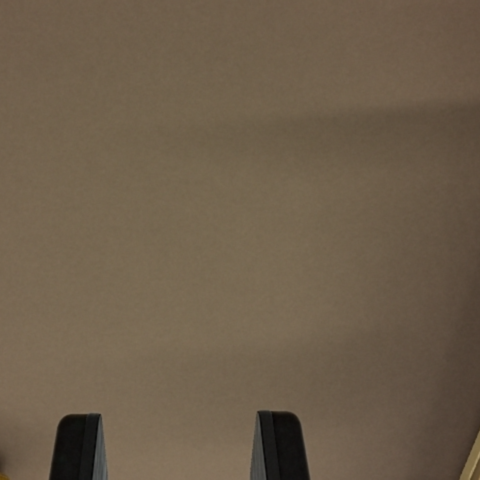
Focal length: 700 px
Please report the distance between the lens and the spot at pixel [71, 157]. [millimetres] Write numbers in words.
two hundred seventy millimetres

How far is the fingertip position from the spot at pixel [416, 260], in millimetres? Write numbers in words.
two hundred forty-four millimetres

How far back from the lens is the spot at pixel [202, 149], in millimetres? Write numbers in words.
two hundred seventy-six millimetres

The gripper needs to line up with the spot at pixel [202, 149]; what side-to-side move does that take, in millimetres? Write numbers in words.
right by nine millimetres

